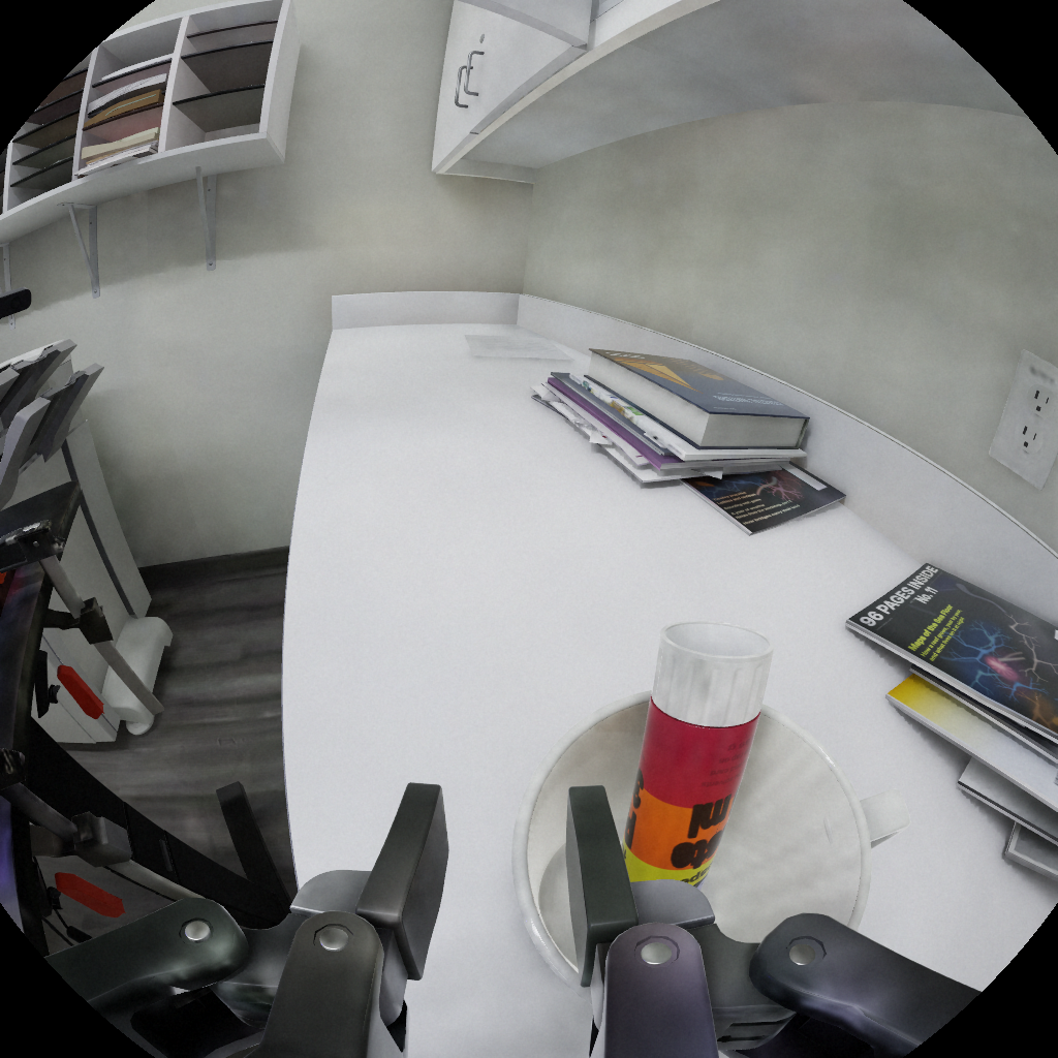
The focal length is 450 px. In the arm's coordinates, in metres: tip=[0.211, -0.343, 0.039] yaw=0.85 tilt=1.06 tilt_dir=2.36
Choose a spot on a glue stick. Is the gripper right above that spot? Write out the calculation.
Glue stick: at (670, 803)
Where the gripper would land: (495, 891)
Offset right in the picture ≈ 0.040 m
Offset up in the picture ≈ 0.006 m
Picture right, in the arm's axes = (cos(yaw), sin(yaw)) = (cos(0.85), sin(0.85)) = (0.660, 0.751)
Picture up, in the arm's axes = (-sin(yaw), cos(yaw)) = (-0.751, 0.660)
Move = offset right × picture right + offset up × picture up = 0.040 × (0.660, 0.751) + 0.006 × (-0.751, 0.660) = (0.022, 0.034) m
New position = tip + move = (0.211, -0.343) + (0.022, 0.034) = (0.233, -0.309) m
Length of the move = √(0.022² + 0.034²) = 0.040 m
Lined up (within 0.02 m)? 0.040 ≥ 0.02, so no
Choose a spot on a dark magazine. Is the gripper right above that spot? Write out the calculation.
Dark magazine: at (992, 629)
Where the gripper would land: (495, 891)
Offset right in the picture ≈ 0.394 m
Offset up in the picture ≈ 0.101 m
Picture right, in the arm's axes = (cos(yaw), sin(yaw)) = (cos(0.85), sin(0.85)) = (0.660, 0.751)
Picture up, in the arm's axes = (-sin(yaw), cos(yaw)) = (-0.751, 0.660)
Move = offset right × picture right + offset up × picture up = 0.394 × (0.660, 0.751) + 0.101 × (-0.751, 0.660) = (0.184, 0.363) m
New position = tip + move = (0.211, -0.343) + (0.184, 0.363) = (0.395, 0.020) m
Length of the move = √(0.184² + 0.363²) = 0.407 m
Lined up (within 0.02 m)? 0.407 ≥ 0.02, so no
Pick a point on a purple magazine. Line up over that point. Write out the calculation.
Purple magazine: at (653, 458)
Where the gripper would land: (495, 891)
Offset right in the picture ≈ 0.134 m
Offset up in the picture ≈ 0.356 m
Picture right, in the arm's axes = (cos(yaw), sin(yaw)) = (cos(0.85), sin(0.85)) = (0.660, 0.751)
Picture up, in the arm's axes = (-sin(yaw), cos(yaw)) = (-0.751, 0.660)
Move = offset right × picture right + offset up × picture up = 0.134 × (0.660, 0.751) + 0.356 × (-0.751, 0.660) = (-0.179, 0.336) m
New position = tip + move = (0.211, -0.343) + (-0.179, 0.336) = (0.032, -0.007) m
Length of the move = √((-0.179)² + 0.336²) = 0.381 m
Lined up already (within 0.02 m)? 0.381 ≥ 0.02, so no
